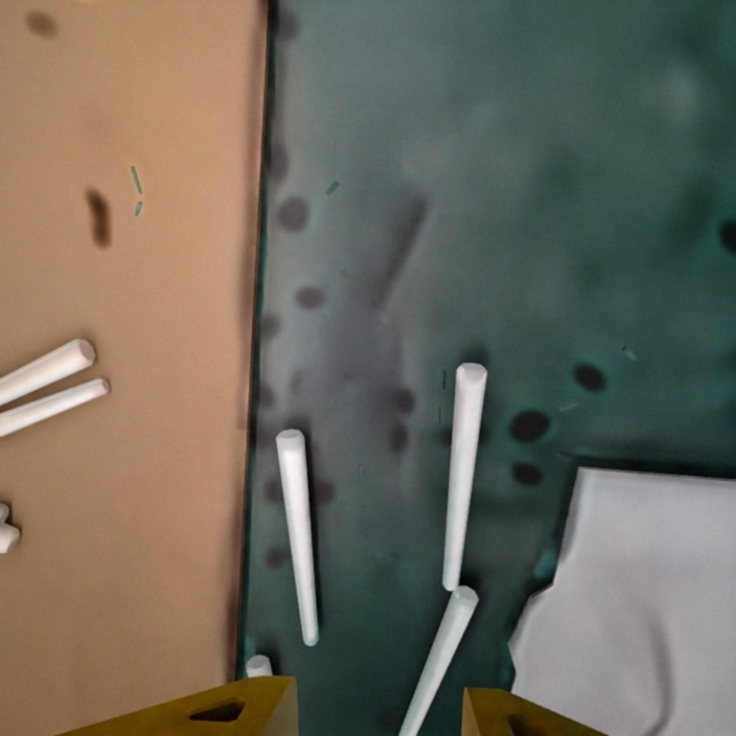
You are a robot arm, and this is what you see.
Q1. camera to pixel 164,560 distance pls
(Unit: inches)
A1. 6.2 inches.

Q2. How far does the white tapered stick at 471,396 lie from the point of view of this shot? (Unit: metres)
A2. 0.139 metres.

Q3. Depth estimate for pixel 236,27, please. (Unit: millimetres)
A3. 123 millimetres.

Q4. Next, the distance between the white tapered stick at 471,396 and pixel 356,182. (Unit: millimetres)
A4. 47 millimetres.

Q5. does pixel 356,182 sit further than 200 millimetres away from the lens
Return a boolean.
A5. False

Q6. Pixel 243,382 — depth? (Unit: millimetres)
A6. 143 millimetres.

